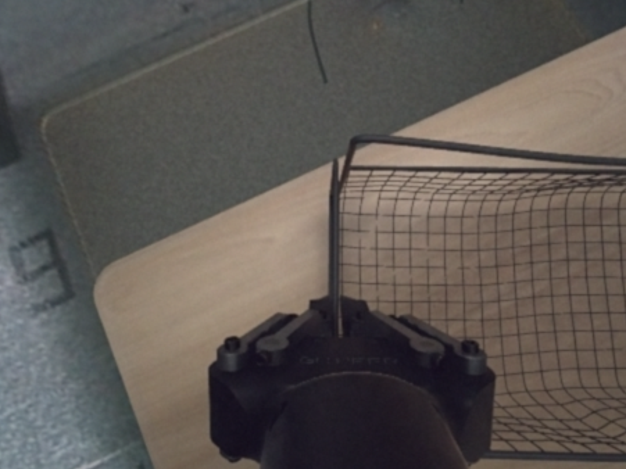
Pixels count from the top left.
The distance from the camera to the black wire mesh basket at pixel (335, 224) is 7.2 in.
The Euclidean distance from the black wire mesh basket at pixel (335, 224) to the surface at (114, 319) measures 8.2 in.
From the look of it, the surface at (195, 457) is 10.4 in from the camera.
The surface at (497, 412) lies at roughly 10.4 in from the camera.
Checking the surface at (240, 430) against the surface at (523, 272), the one with less depth is the surface at (240, 430).
Checking the surface at (365, 378) against the surface at (114, 319), the farther from the camera turns out to be the surface at (114, 319).
The real-world distance between the surface at (523, 272) and the surface at (240, 430) is approximately 10.1 in.
The real-world distance between the surface at (569, 222) and the surface at (365, 378) is approximately 10.9 in.
